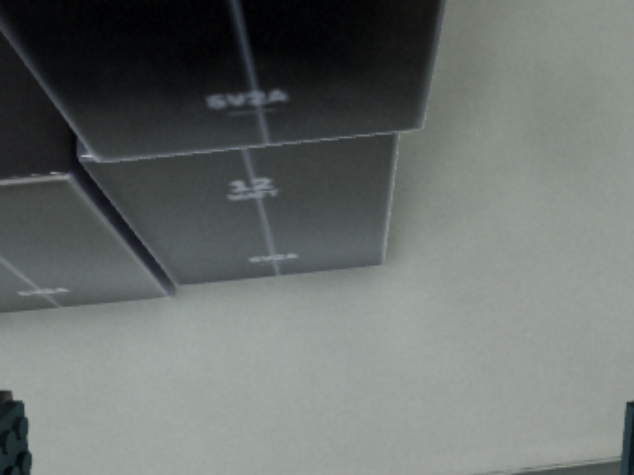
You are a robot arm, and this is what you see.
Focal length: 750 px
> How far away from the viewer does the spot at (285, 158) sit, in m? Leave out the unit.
0.177
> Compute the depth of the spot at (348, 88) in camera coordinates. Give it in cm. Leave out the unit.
14.7
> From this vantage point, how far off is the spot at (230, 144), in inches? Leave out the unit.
6.4
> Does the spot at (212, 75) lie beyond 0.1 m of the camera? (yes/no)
Yes
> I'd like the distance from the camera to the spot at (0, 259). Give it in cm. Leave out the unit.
21.1
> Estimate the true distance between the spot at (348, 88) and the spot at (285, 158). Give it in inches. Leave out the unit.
1.4
